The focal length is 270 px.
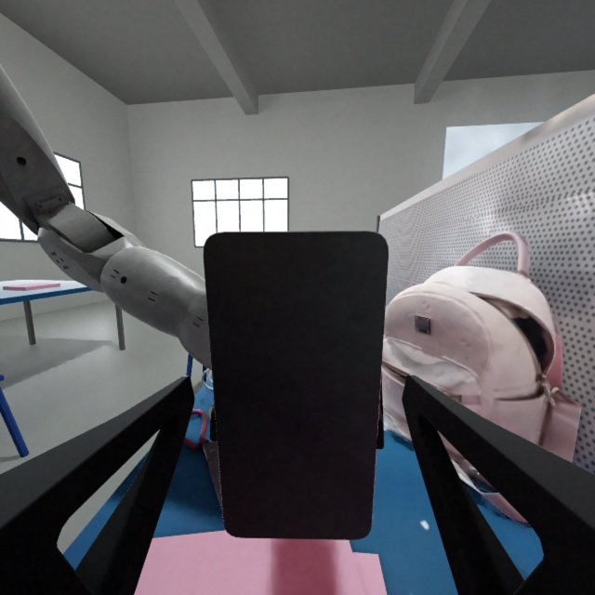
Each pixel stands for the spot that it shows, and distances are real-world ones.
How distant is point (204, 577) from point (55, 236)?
1.561 feet

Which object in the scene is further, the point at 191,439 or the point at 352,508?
the point at 191,439

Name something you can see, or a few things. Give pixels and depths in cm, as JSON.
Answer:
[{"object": "black phone", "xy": [277, 482], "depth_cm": 13.7}, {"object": "pink sheet", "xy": [372, 572], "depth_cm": 24.1}]

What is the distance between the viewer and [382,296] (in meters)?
0.117

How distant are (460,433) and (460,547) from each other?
0.033m

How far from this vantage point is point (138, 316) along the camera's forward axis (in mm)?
383

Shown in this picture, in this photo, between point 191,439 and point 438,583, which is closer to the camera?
point 438,583

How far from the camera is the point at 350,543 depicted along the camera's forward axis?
0.885 ft

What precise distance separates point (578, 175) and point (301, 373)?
552mm

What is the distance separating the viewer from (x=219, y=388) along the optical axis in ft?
0.418

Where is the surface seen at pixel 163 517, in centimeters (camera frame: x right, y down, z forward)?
(-14.7, 24.0, 29.5)

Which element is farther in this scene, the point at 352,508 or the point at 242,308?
the point at 352,508

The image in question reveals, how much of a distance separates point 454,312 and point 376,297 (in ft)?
1.014

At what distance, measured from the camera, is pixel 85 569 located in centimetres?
7.5

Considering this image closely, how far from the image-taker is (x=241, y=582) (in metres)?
0.231

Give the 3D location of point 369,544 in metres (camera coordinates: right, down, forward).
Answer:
(0.072, 0.246, 0.269)

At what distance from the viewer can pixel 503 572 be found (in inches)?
2.82

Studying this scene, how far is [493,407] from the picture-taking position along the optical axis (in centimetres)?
35.2
